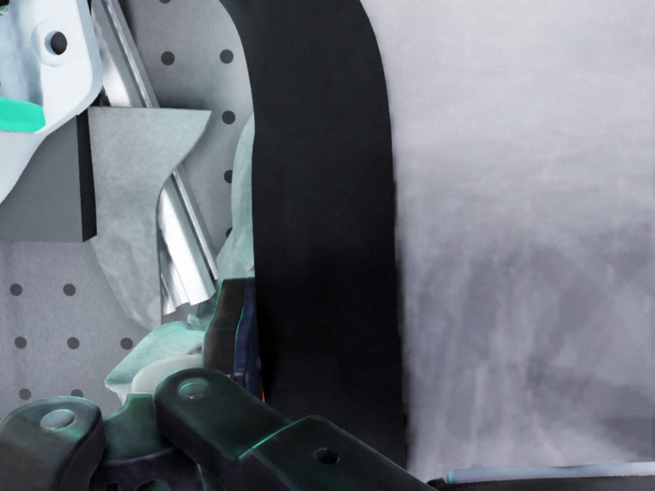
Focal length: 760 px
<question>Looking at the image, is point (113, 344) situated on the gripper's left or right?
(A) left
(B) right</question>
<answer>(A)</answer>
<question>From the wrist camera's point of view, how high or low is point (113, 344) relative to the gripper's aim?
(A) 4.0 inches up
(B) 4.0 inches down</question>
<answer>(B)</answer>
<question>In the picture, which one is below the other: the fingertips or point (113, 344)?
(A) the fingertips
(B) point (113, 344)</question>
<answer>(B)</answer>
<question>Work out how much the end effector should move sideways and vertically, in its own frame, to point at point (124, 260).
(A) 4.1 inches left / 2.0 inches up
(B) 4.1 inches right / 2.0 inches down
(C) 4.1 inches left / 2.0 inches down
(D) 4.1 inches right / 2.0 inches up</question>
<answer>(C)</answer>
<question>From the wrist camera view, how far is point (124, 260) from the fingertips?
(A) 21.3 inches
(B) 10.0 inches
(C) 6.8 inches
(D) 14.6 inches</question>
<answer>(C)</answer>
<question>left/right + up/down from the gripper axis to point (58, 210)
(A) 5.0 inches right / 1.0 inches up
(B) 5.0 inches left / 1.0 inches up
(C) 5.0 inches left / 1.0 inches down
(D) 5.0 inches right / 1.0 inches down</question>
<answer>(C)</answer>
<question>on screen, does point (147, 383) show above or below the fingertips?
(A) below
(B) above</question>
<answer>(A)</answer>
